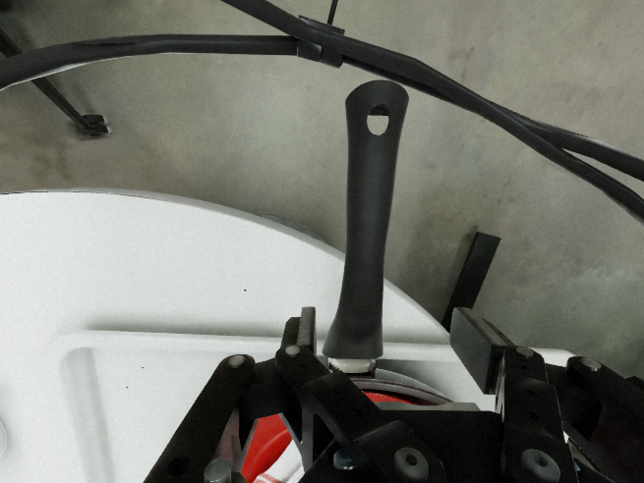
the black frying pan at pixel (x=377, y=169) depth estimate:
16.0 centimeters
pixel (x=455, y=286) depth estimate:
100.9 centimeters
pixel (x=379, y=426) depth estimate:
7.4 centimeters
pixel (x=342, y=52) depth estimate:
8.7 centimeters
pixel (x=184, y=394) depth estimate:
29.6 centimeters
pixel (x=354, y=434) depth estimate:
7.2 centimeters
